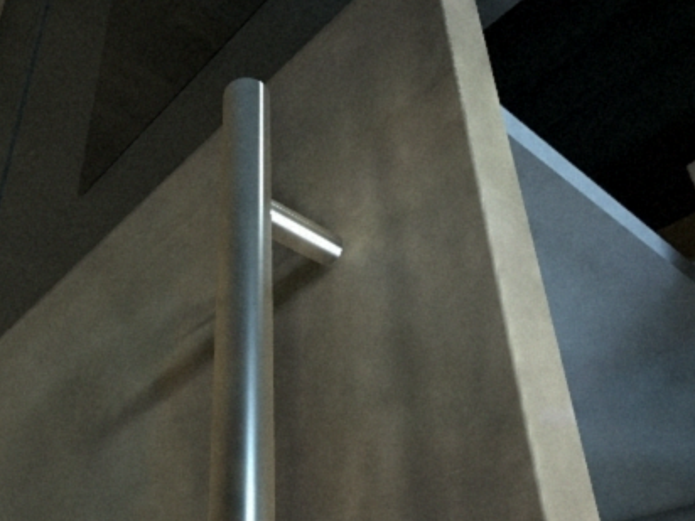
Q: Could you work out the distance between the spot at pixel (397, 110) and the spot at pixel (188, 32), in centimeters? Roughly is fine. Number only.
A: 26
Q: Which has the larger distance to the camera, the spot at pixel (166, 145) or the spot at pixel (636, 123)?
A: spot at pixel (166, 145)
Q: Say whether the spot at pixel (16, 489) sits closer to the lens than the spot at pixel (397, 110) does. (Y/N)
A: N
